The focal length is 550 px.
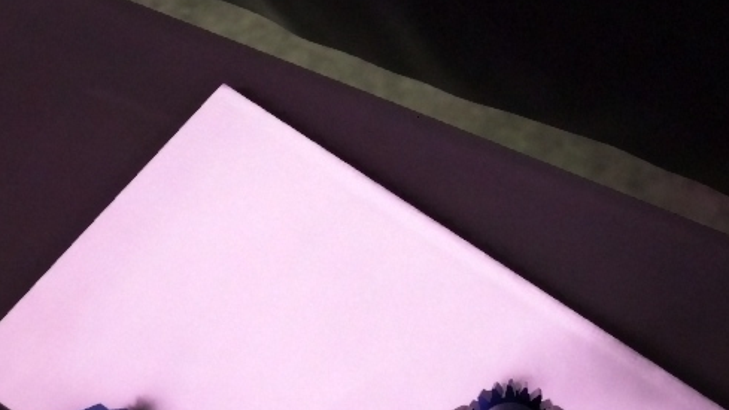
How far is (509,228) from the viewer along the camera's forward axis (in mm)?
195

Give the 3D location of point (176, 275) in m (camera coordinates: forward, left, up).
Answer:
(0.218, 0.059, -0.024)

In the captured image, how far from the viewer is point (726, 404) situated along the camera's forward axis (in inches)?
6.18

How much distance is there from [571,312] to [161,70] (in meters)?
0.190

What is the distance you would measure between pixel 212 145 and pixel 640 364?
173 millimetres

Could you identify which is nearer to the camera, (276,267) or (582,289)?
(582,289)

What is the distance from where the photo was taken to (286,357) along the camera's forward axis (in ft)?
0.649

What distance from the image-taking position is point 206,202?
0.734 ft

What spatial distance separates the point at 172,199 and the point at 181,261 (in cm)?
2.4

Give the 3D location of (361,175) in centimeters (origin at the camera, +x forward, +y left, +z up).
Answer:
(21.0, -0.2, 1.1)

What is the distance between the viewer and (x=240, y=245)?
0.705ft

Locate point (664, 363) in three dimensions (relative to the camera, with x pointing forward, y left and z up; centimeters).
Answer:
(16.6, -10.0, -5.4)

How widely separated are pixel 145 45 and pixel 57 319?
4.40 inches

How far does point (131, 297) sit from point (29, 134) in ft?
0.287

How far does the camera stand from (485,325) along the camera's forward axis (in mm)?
181

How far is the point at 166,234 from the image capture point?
22.4cm

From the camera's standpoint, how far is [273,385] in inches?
7.73

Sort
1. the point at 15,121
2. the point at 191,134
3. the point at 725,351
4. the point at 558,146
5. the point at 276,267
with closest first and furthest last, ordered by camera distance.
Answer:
the point at 725,351
the point at 276,267
the point at 191,134
the point at 15,121
the point at 558,146

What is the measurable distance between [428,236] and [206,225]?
0.260ft

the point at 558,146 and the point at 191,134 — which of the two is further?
the point at 558,146

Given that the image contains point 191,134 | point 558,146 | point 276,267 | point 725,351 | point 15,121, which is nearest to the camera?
point 725,351

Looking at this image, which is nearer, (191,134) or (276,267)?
(276,267)

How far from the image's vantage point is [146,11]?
0.268 meters
